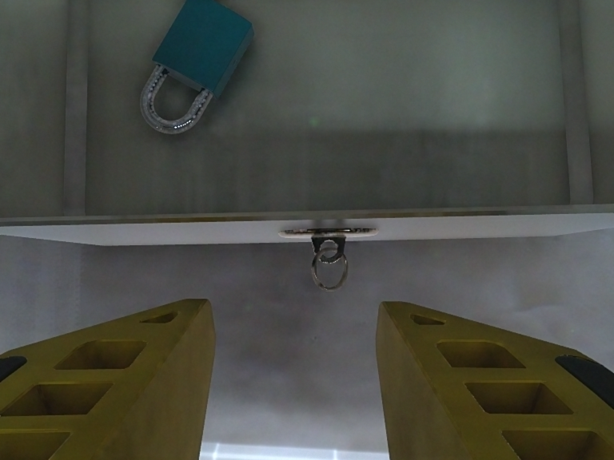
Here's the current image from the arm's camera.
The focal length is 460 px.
the padlock depth estimate: 14.2 cm.
point (208,453) along-axis distance ahead of gripper: 1.4 cm.
sideways move to the padlock: 2.8 cm left.
